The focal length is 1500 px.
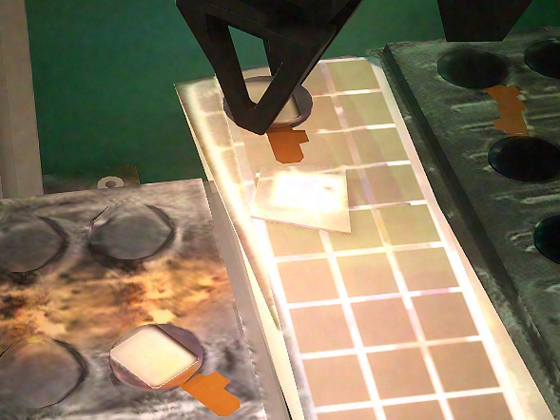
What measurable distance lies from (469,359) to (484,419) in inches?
1.40

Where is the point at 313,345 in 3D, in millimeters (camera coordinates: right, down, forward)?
(15, 60, 664)

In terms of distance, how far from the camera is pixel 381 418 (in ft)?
2.073

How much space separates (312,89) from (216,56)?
0.572 ft

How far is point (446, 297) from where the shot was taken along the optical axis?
691mm

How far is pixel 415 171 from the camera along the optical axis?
76.4cm

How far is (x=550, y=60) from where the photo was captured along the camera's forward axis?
0.890 metres

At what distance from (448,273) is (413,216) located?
44mm

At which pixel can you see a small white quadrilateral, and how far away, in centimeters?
(320, 190), 74.6 centimeters

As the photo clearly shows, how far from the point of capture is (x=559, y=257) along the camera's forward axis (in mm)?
752

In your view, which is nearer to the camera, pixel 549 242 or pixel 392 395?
pixel 392 395

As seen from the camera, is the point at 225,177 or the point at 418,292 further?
the point at 225,177

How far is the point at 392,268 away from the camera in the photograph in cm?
70.6

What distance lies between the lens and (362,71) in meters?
0.833

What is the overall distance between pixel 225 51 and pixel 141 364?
14.2 centimetres

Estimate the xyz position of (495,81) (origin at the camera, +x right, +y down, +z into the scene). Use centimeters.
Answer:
(12.5, -7.5, 87.1)

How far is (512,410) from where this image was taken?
2.092ft

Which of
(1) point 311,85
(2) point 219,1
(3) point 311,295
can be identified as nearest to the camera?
(2) point 219,1
